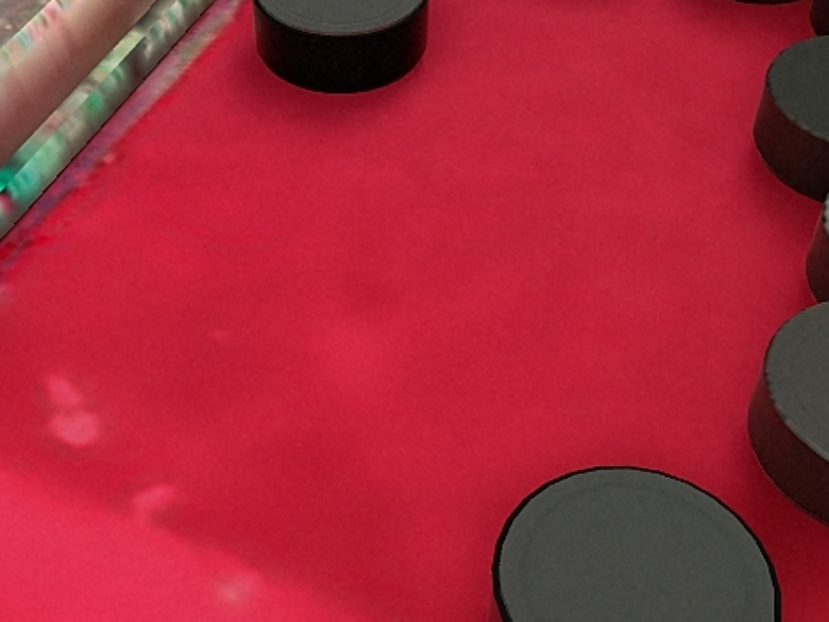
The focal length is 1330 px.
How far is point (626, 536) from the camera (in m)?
0.165
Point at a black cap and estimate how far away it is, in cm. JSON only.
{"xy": [363, 9], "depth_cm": 25.1}
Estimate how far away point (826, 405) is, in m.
0.182
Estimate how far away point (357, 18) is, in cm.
24.9
